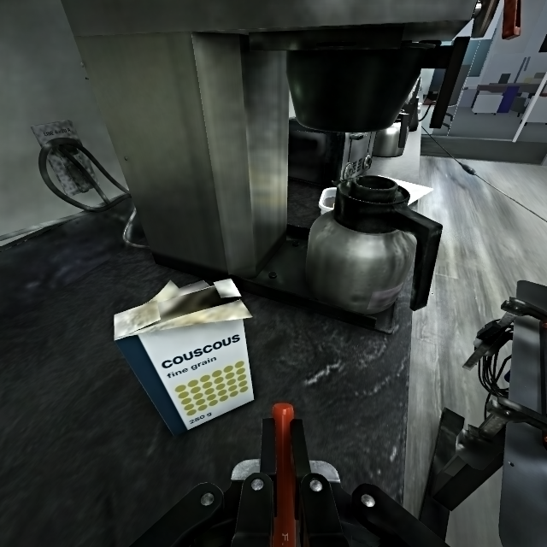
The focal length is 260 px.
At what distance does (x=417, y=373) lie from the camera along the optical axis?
126.4 cm

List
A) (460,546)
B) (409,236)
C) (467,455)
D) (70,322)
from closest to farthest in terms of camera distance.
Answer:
(409,236) < (70,322) < (467,455) < (460,546)

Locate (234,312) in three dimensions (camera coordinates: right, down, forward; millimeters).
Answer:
(-30, 30, 200)

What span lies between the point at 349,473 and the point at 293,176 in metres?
0.811

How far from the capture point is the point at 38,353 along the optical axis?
0.375 metres

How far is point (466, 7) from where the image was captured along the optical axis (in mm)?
181

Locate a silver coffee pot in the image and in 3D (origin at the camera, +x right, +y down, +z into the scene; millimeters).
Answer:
[372, 266], at (131, -10, 349)

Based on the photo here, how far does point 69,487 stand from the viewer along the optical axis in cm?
25.2

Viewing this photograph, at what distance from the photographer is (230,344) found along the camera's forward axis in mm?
240

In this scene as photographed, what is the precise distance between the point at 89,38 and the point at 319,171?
61.5 centimetres

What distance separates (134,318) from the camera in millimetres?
198

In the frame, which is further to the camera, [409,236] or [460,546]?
[460,546]

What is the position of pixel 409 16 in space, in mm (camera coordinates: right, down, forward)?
(101, -190, 194)

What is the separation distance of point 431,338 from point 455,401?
1.121ft

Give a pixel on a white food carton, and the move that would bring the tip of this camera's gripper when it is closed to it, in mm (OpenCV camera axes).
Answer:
[194, 332], offset (-69, -42, 65)

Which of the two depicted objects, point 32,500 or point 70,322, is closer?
point 32,500

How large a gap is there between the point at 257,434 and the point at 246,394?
0.137ft

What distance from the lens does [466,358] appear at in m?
1.323

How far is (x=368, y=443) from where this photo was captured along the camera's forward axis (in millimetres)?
276
